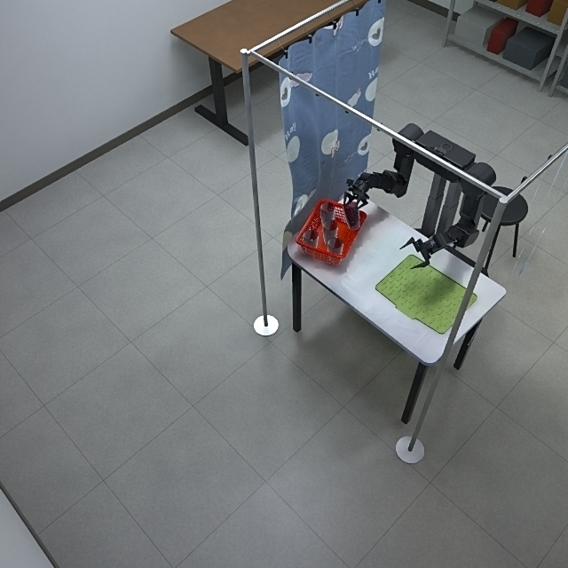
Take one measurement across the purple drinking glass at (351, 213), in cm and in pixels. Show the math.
True span ≈ 13.8 cm
Opposite edges: (349, 202), (355, 229)
Span in pixels = √((355 - 349)² + (229 - 202)²) = 28 px
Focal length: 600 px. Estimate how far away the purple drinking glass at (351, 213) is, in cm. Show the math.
Depth = focal length × true span / span in pixels = 600 × 13.8 / 28 = 295.7 cm
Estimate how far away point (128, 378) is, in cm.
348.3
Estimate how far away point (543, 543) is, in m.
2.884
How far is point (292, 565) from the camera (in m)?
2.847
